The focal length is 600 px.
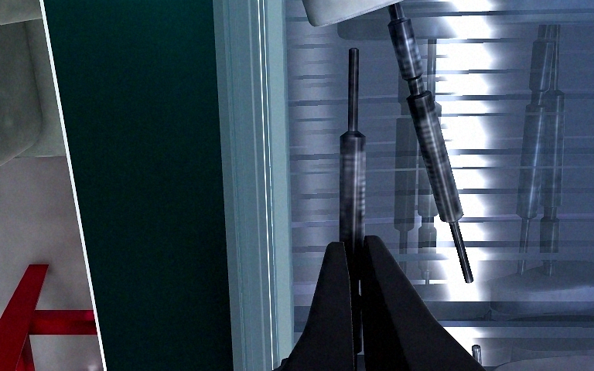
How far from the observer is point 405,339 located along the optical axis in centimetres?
9.3

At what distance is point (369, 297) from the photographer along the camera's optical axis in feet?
0.396

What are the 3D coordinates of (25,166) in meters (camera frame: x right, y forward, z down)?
(-0.427, 0.954, -0.030)

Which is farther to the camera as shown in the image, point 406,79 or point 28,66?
point 28,66

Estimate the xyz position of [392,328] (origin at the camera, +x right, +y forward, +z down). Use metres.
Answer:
(0.015, 0.097, 0.023)

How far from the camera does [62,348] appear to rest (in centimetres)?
106.2

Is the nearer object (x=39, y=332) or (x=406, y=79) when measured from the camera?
(x=406, y=79)

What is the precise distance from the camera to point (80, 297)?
1029 mm

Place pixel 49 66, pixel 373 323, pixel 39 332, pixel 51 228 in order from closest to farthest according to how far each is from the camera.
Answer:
pixel 373 323, pixel 49 66, pixel 39 332, pixel 51 228

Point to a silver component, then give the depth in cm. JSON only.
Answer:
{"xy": [426, 107], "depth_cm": 13.7}

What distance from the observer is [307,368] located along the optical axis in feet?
0.298

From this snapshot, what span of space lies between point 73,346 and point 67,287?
0.379 ft

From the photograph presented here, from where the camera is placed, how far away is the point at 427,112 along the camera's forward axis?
0.137 m

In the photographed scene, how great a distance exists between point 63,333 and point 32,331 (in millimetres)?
45

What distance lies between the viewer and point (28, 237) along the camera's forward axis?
0.993 metres

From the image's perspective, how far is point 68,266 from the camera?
3.313ft

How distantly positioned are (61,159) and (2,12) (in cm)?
74.3
